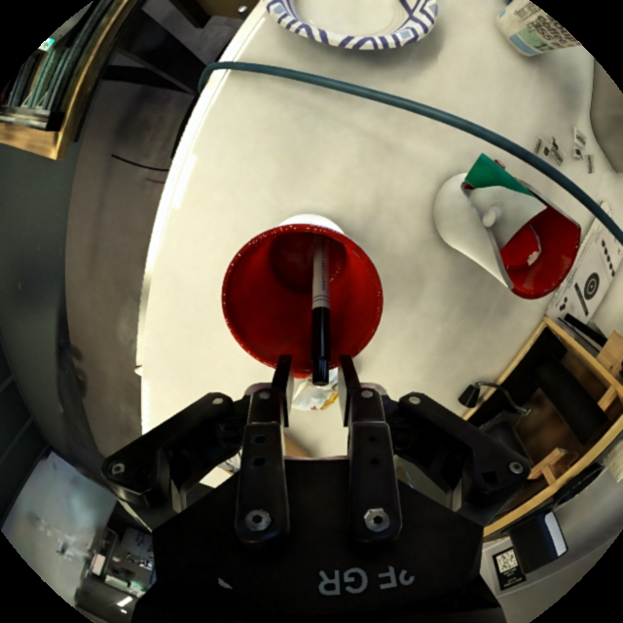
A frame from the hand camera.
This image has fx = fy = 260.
Measure how far the spot at pixel (418,54) and the black cylinder near (554,373) are from each other. Use cm. Format: JSON -> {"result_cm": 41.5}
What's the depth to the black cylinder near (554,373)? Use cm. Format: JSON -> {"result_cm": 24.6}
hey which is further back, the dark blue cable near (495,139) or the spot at pixel (308,270)
Format: JSON -> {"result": "spot at pixel (308,270)"}
What is the true 3D distance from the dark blue cable near (495,139) to the spot at pixel (410,332)? Use cm. Format: JSON -> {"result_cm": 21.1}
Report the depth value at the spot at pixel (141,443). Use cm. Format: JSON -> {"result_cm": 6.5}
please estimate depth for the spot at pixel (317,61)
Use cm. Format: JSON -> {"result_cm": 15.4}
nearer the camera? the spot at pixel (410,332) or the spot at pixel (418,54)
Format: JSON -> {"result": "spot at pixel (418,54)"}
What is the depth value of the spot at pixel (568,379)? Use cm. Format: JSON -> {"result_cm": 22.3}
